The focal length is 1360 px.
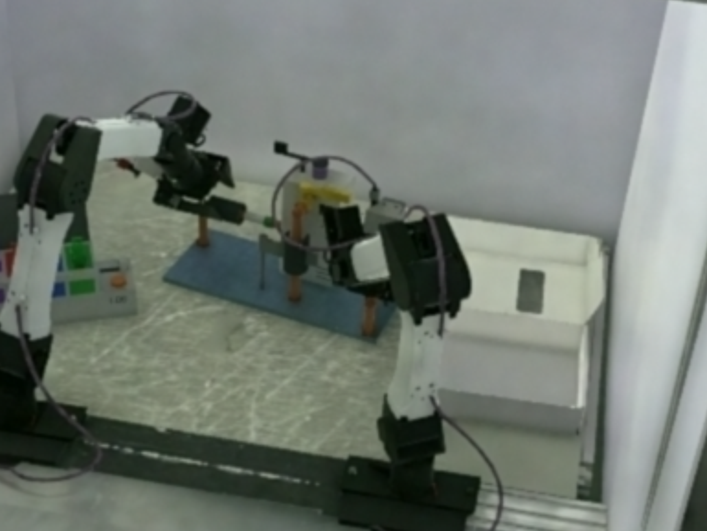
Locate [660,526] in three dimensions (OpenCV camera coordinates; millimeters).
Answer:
(332, 282, 1469)

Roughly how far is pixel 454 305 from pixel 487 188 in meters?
0.82

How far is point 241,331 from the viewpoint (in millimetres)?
2313

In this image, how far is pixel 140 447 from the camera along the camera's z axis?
207.4 cm

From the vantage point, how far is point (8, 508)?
1.96 metres

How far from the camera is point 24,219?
1.98 meters

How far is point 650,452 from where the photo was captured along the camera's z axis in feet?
5.36

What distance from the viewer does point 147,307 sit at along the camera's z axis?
2.35m

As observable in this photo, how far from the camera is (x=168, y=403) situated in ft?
7.09

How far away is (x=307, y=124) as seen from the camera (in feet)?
8.49

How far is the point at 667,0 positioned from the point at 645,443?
0.92 metres

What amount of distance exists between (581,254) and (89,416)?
92.3cm

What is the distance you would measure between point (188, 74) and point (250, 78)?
0.12 meters

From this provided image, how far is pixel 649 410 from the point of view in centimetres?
171.3

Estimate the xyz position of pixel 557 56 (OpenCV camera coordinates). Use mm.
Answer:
(364, -374, 2399)

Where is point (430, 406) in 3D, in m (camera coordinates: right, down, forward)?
(0.109, 0.199, 1.918)

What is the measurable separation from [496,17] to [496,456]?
2.580 ft
